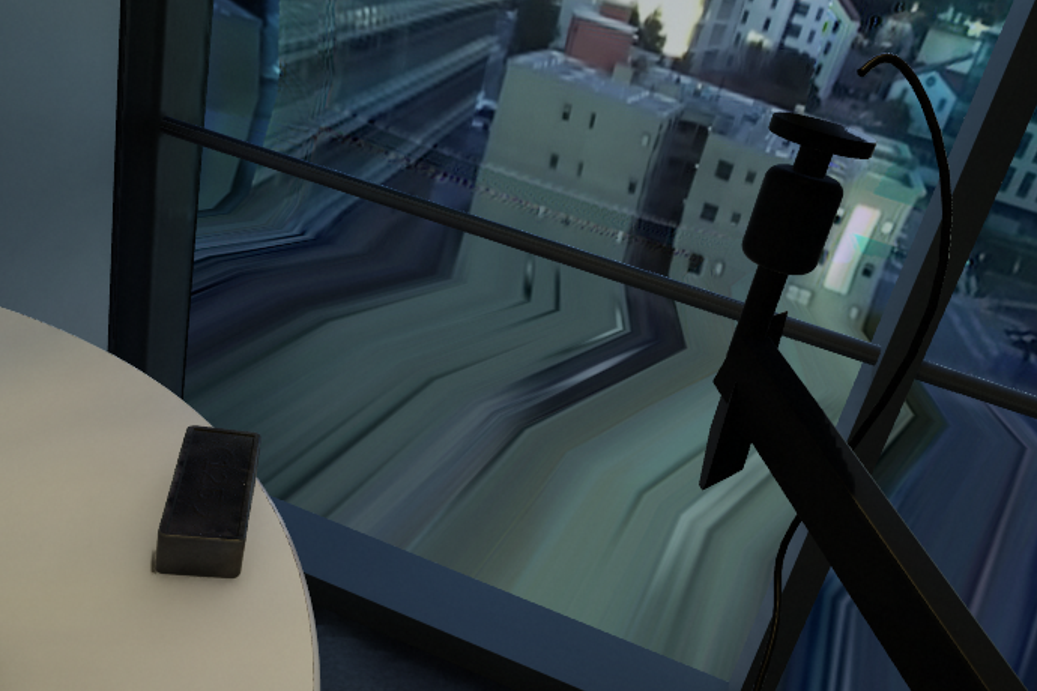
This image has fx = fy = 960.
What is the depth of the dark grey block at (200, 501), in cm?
57.6
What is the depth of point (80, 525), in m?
0.589
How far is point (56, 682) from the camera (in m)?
0.481
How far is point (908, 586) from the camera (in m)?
0.346
